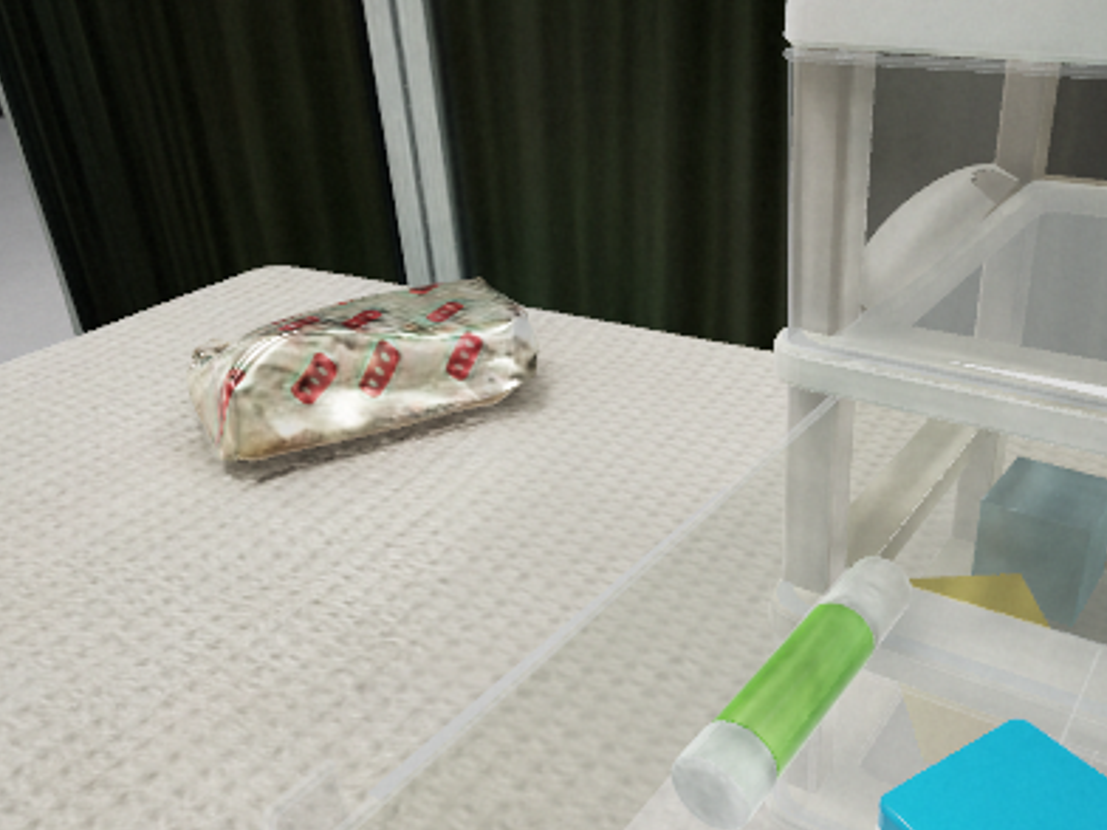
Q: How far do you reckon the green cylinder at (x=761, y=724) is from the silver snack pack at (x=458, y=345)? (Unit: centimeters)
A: About 32.7 cm, straight-line.
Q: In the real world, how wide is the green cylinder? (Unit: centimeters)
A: Somewhere near 1.4 cm.
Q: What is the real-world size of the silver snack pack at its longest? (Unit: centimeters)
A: I'd say 14.9 cm.
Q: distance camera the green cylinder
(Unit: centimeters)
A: About 17.5 cm.
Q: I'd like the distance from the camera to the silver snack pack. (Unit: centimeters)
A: About 46.4 cm.
